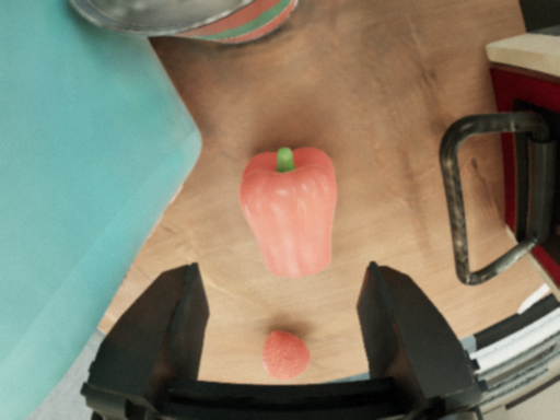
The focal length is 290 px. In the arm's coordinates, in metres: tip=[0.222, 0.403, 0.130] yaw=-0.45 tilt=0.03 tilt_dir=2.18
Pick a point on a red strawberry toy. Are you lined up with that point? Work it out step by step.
Red strawberry toy: at (286, 349)
Where the gripper would land: (284, 227)
Error right in the image ≈ 0.002 m
Error up in the image ≈ -0.126 m
Image right, in the arm's axes = (cos(yaw), sin(yaw)) = (cos(-0.45), sin(-0.45)) = (0.900, -0.435)
Image up, in the arm's axes = (-sin(yaw), cos(yaw)) = (0.435, 0.900)
Move = error right · image right + error up · image up = 0.002 · (0.900, -0.435) + (-0.126) · (0.435, 0.900) = (-0.053, -0.114) m
Target = tip + move = (0.222, 0.403) + (-0.053, -0.114) = (0.169, 0.289) m
Distance to move = √((-0.053)² + (-0.114)²) = 0.126 m
Lined up (within 0.02 m)? 0.126 ≥ 0.02, so no
